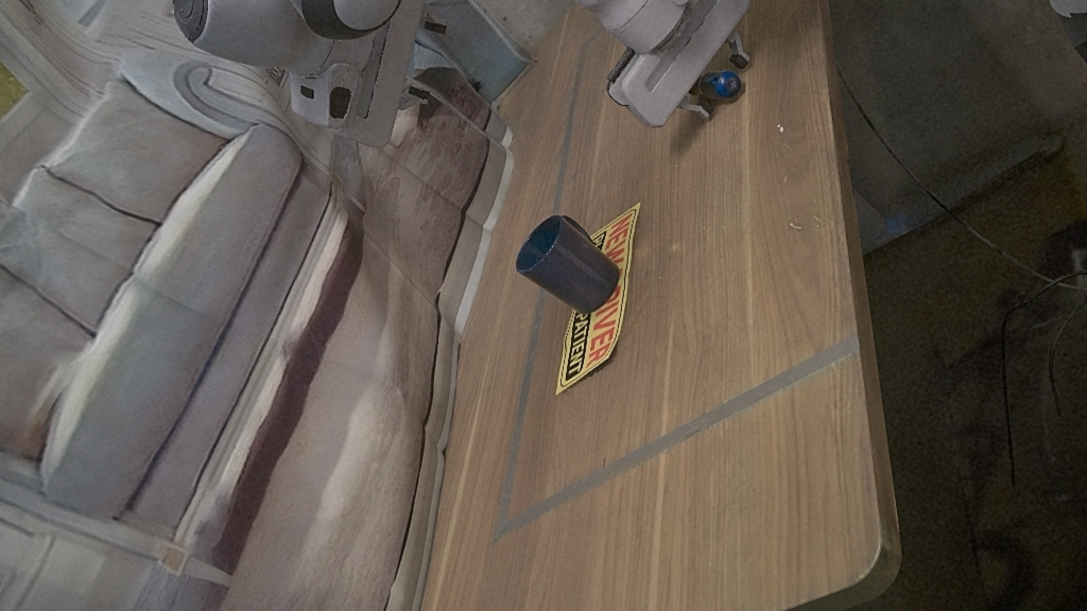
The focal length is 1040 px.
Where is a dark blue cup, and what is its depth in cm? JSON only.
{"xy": [572, 279], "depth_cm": 120.1}
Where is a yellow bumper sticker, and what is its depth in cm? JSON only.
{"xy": [593, 345], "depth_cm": 119.7}
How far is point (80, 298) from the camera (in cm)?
114.8
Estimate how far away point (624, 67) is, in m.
1.251
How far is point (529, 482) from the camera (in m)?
1.138
